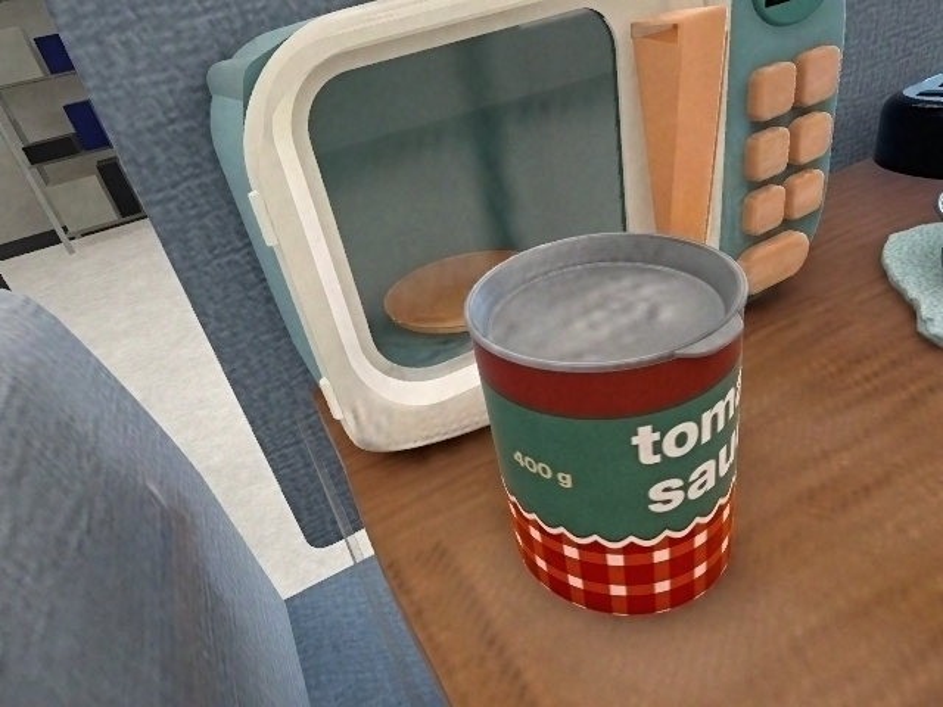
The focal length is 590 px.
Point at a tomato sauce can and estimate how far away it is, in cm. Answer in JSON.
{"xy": [576, 380], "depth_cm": 11.8}
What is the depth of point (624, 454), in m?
0.126
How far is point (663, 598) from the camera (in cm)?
15.2
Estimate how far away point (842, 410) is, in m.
0.206
